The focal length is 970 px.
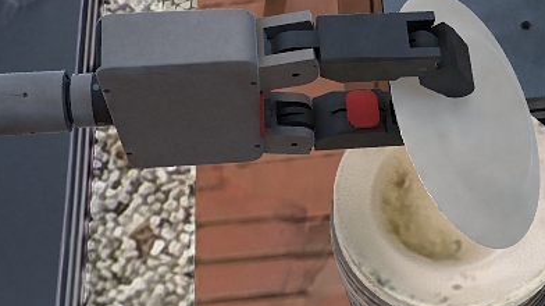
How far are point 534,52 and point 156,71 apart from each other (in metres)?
0.541

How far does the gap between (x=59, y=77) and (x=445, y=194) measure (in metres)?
0.311

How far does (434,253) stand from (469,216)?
15.7 cm

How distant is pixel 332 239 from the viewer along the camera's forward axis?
94.8 centimetres

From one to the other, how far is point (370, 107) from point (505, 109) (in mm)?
121

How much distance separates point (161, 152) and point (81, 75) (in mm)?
96

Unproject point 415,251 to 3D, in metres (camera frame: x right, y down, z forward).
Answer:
(0.136, 0.094, 0.917)

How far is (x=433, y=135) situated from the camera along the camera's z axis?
75.3 centimetres

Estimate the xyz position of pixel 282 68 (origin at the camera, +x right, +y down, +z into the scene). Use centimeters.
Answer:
(0.8, -6.1, 70.3)

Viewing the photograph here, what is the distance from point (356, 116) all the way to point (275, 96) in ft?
0.230

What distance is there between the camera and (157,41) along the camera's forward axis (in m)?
0.693

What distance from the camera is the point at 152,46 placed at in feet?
2.268

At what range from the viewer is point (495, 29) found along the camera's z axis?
3.607 ft

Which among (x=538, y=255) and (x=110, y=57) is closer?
(x=110, y=57)

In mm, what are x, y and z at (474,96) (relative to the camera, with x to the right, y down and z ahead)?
(168, -47, 792)

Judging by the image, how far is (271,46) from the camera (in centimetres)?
71.6

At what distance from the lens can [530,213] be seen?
849mm

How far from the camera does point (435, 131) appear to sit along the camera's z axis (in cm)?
75.6

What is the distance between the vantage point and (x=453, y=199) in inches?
29.74
